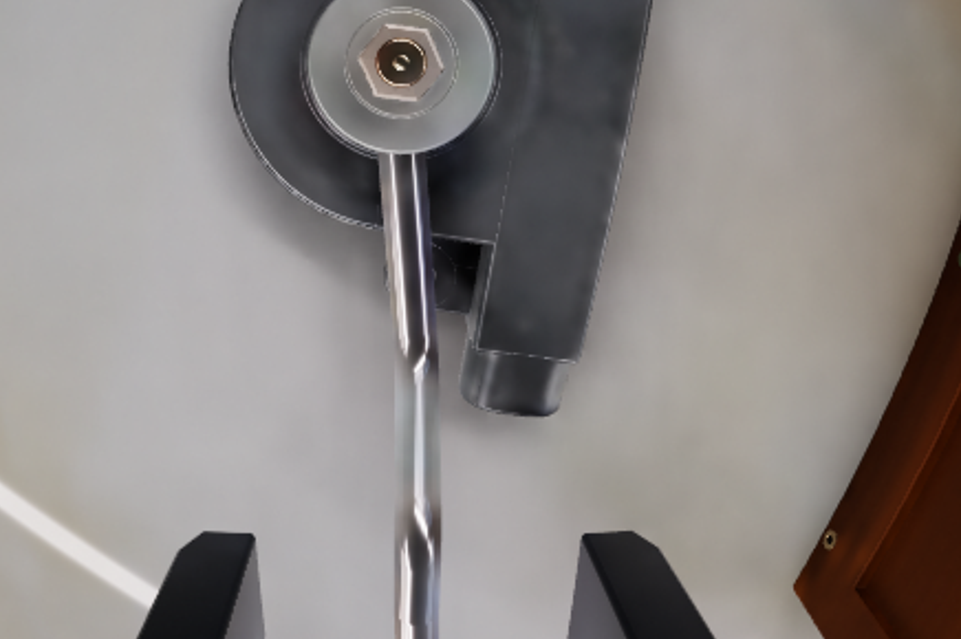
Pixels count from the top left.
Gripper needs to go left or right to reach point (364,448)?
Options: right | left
left
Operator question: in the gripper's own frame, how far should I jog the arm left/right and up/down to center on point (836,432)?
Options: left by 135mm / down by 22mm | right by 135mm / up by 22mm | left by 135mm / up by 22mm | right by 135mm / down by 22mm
right by 135mm / down by 22mm
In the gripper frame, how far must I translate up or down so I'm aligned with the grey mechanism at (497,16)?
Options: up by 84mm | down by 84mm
up by 84mm
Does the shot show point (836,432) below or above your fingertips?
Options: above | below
above
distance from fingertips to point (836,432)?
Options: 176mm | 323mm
176mm
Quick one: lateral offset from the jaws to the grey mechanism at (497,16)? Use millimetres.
right by 17mm
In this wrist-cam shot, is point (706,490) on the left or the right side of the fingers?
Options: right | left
right
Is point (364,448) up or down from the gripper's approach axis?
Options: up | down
down
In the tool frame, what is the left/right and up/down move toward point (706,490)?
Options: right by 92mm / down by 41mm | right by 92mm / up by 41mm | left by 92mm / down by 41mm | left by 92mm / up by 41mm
right by 92mm / down by 41mm
